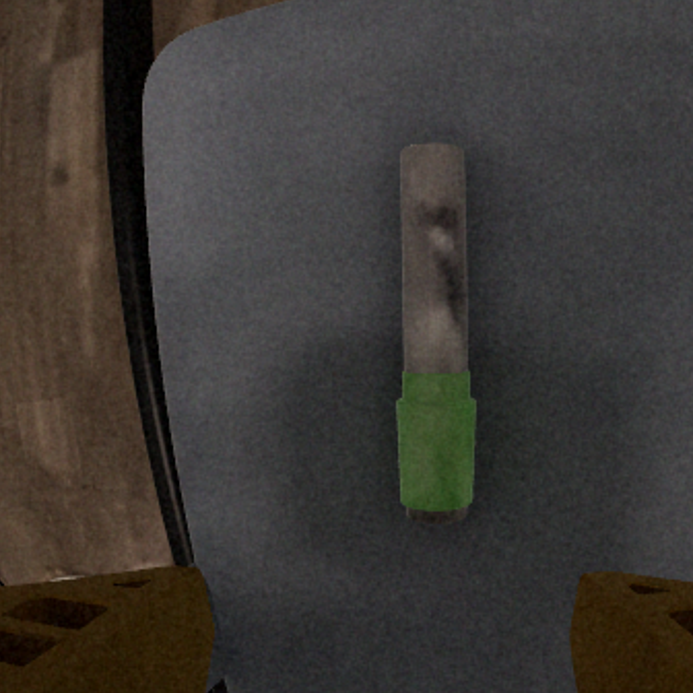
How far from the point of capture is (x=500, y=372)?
15.6 cm

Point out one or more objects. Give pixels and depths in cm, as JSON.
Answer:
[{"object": "green capped marker", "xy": [421, 207], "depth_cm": 14.5}]

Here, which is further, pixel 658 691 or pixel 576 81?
pixel 576 81

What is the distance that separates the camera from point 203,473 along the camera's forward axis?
0.182m

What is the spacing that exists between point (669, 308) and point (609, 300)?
0.056 feet

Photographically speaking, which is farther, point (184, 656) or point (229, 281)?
point (229, 281)

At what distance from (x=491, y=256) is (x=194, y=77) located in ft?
0.362

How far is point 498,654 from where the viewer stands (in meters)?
0.159

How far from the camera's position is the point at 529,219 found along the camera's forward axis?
0.153 meters

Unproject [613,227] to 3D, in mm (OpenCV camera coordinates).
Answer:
(71, -32, 147)

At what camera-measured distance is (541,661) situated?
15.6 centimetres

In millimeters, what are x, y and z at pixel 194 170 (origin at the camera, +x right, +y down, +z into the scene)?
(-48, -54, 178)

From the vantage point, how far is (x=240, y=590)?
0.590 ft

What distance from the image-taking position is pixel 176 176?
180 millimetres

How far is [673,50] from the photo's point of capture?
0.139m

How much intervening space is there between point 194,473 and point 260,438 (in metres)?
0.028

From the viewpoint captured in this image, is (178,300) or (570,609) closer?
(570,609)

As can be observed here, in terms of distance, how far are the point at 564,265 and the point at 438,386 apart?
0.156ft
